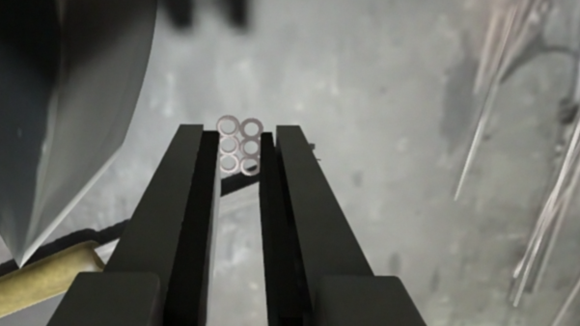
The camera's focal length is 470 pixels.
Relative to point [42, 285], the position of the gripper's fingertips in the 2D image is higher.
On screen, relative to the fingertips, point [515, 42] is higher.
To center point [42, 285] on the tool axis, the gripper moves 6cm left and 6cm down.
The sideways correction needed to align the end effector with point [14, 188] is 5cm left.
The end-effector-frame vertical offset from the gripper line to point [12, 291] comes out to 7cm down.
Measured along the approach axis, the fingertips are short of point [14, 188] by 1cm.
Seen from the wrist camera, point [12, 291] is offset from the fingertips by 7cm left.
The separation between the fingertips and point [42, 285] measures 10cm.
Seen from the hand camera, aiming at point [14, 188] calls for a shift down.
